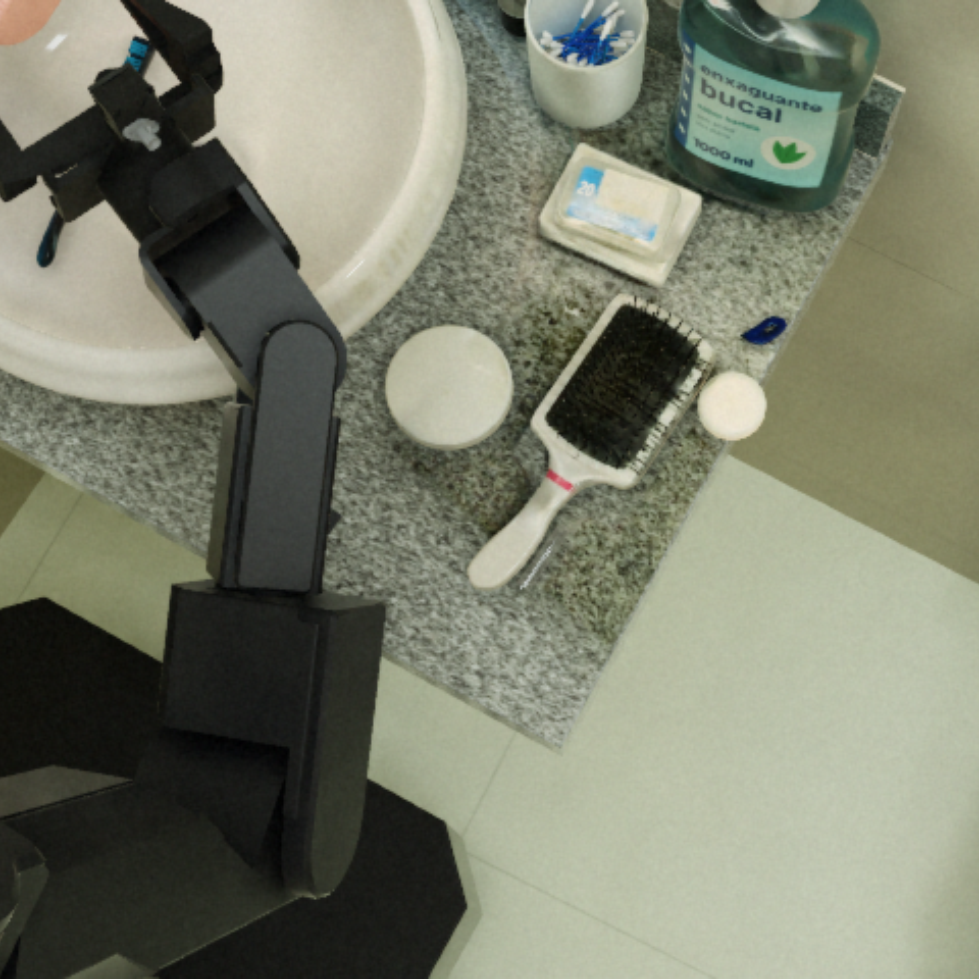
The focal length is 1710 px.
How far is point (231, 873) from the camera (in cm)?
88.2
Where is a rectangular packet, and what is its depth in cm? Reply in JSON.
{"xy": [610, 204], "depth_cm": 116.8}
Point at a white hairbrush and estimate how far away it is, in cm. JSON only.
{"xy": [633, 370], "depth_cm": 115.6}
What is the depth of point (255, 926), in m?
1.690
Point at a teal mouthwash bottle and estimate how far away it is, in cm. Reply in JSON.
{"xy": [765, 139], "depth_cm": 112.4}
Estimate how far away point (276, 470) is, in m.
0.933
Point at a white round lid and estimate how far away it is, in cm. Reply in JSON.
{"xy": [447, 390], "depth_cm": 115.6}
